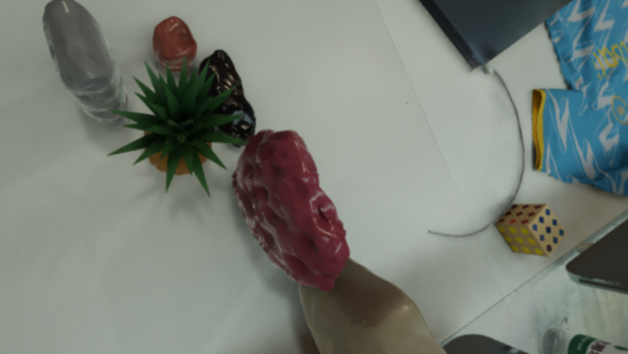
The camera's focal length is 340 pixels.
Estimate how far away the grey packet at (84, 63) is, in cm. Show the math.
Real size ≈ 5.1 cm
Edges: (57, 73), (112, 53)
Apparent size = sqrt((112 - 57)^2 + (73 - 53)^2) = 59 px
Distance = focal length * real size / apparent size = 340 * 5.1 / 59 = 29.4 cm
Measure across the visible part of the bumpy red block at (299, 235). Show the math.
Real size ≈ 15.7 cm
Edges: (254, 135), (325, 291)
Apparent size = sqrt((325 - 254)^2 + (291 - 135)^2) = 171 px
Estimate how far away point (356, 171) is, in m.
0.514
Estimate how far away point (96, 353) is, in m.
0.383
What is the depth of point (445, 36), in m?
0.612
